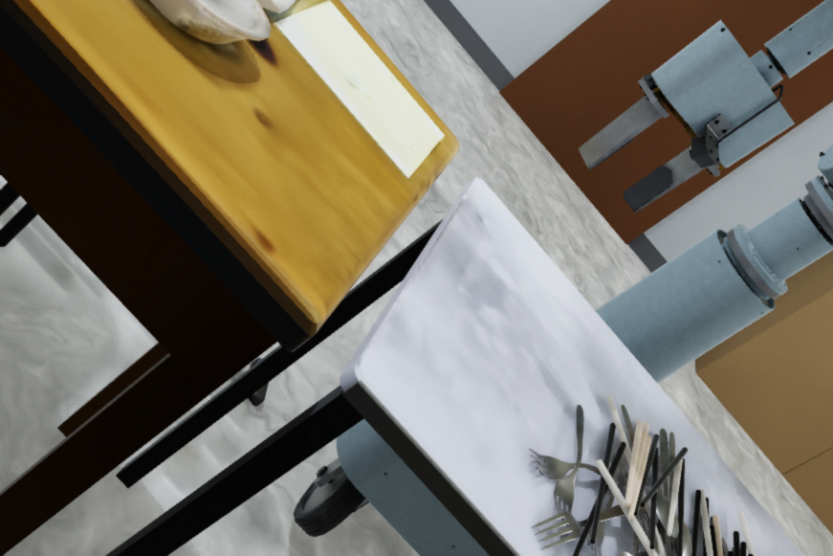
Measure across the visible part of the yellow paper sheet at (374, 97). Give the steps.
Real span ≈ 21.3 cm
Endpoints: (301, 11), (426, 157)
Apparent span = sqrt((426 - 301)^2 + (157 - 11)^2) = 192 px
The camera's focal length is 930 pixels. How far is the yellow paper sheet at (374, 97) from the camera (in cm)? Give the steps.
Depth = focal length * real span / apparent span = 930 * 21.3 / 192 = 103.2 cm
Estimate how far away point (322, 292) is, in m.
0.743
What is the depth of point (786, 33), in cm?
89.7
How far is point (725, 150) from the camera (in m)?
0.950
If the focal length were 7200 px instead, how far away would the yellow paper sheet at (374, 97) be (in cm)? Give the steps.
Depth = focal length * real span / apparent span = 7200 * 21.3 / 192 = 798.8 cm
